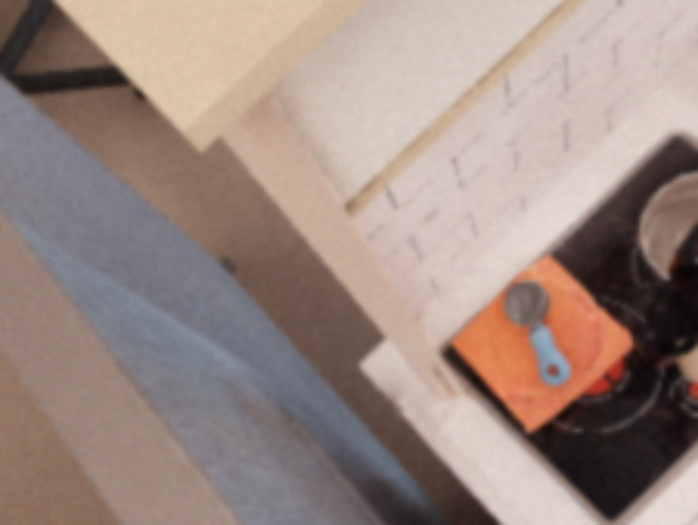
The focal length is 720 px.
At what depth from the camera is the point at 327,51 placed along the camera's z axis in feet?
0.80

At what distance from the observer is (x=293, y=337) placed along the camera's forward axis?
133.8cm

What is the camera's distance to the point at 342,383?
1271mm

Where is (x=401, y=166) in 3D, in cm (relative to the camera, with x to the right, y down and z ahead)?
(2.5, -3.8, 31.5)

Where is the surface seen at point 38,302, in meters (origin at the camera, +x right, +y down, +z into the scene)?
(-0.157, 0.025, 0.387)

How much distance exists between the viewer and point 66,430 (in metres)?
0.35

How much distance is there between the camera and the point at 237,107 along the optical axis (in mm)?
168

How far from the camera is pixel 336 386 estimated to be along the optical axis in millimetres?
1273

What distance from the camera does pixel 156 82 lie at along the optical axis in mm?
170

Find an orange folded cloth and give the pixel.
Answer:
(494, 346)

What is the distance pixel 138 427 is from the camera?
341 mm
